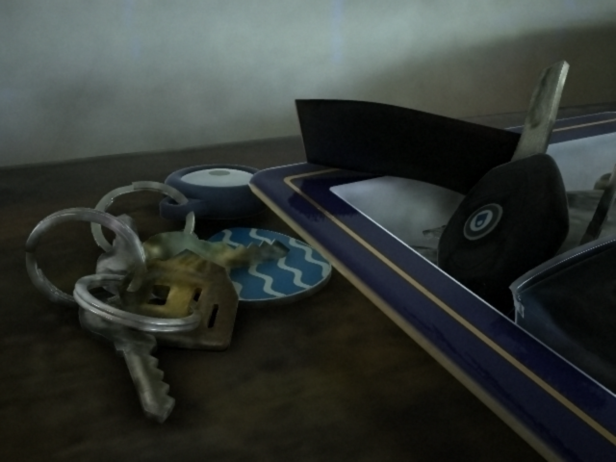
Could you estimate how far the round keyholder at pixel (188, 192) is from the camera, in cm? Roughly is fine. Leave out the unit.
18
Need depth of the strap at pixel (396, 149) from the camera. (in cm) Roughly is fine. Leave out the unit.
17
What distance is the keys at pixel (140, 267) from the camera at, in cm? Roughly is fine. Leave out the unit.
14
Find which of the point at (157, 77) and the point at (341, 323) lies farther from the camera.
point at (157, 77)
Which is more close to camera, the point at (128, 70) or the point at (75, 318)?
point at (75, 318)
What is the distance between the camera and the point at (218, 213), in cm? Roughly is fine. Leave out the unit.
18
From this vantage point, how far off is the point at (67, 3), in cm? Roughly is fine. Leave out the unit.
23
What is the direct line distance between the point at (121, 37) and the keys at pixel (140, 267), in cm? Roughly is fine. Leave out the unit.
14
